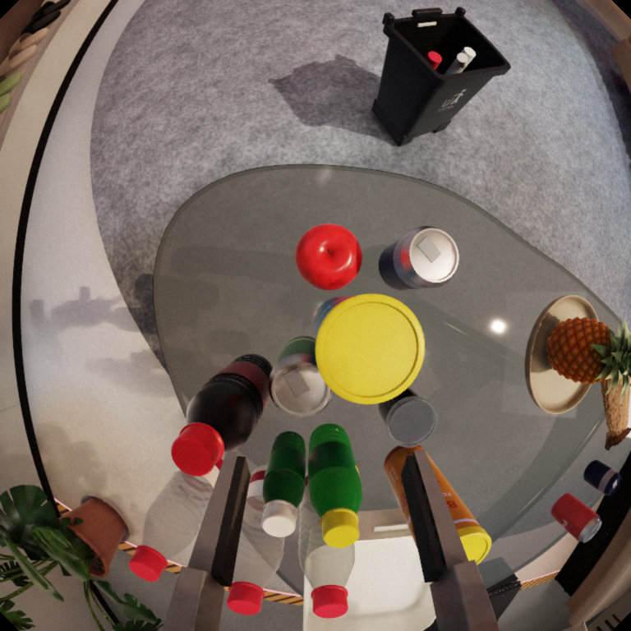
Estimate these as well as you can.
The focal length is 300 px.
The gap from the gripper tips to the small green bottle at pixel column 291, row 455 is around 0.238 m.
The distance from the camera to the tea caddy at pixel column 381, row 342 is 0.176 m.
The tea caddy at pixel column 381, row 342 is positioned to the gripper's right.
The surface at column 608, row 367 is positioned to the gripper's right.
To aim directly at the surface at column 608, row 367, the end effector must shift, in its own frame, down.
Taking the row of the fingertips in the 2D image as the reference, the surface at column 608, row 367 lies above it.
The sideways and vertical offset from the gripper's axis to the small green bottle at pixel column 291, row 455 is 0.031 m left and 0.182 m down.
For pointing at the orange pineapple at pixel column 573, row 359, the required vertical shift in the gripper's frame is down.
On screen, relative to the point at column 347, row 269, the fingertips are lower.
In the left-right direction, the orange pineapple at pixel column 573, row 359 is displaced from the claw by 0.346 m right.
